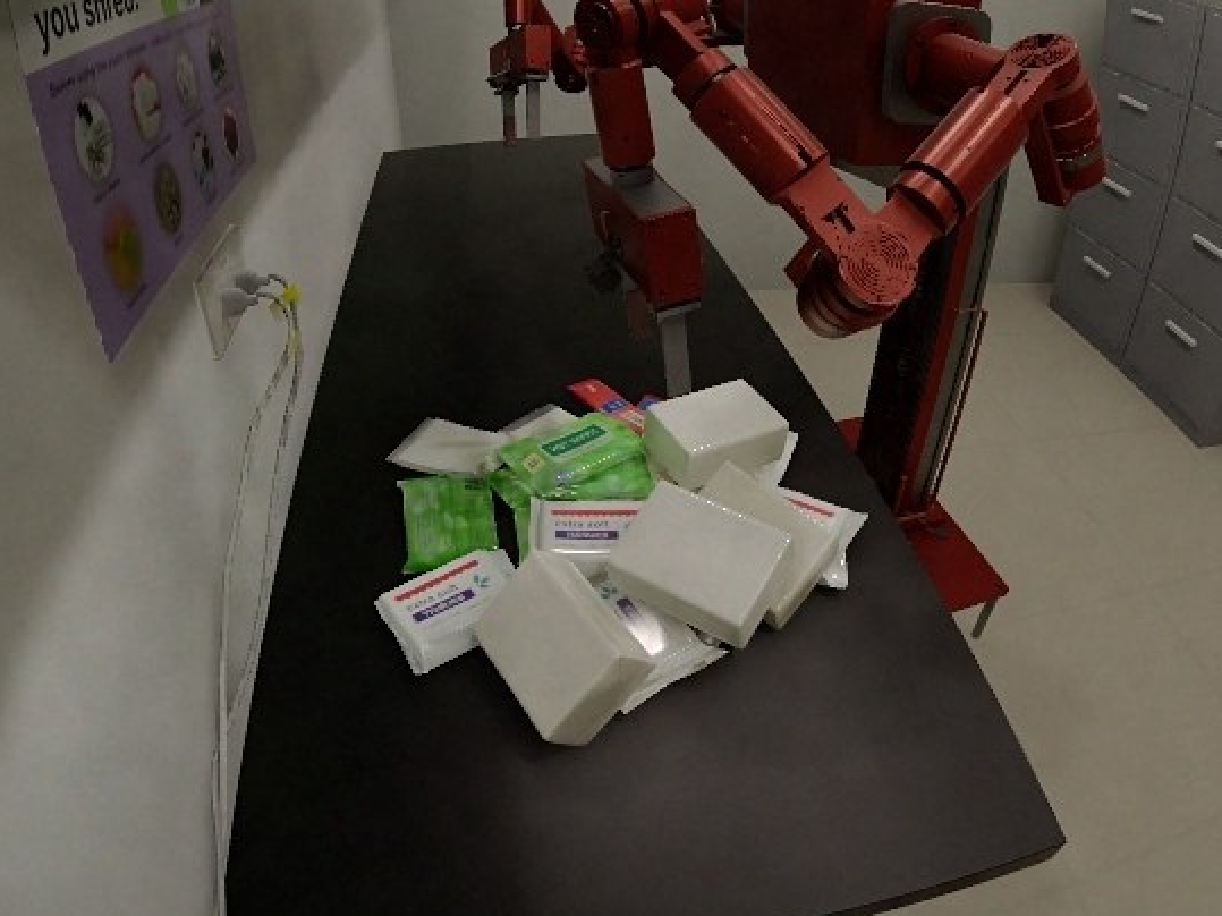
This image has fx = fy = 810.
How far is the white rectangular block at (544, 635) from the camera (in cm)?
61.0
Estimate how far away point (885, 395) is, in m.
1.361
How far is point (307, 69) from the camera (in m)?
1.002
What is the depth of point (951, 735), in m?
0.541
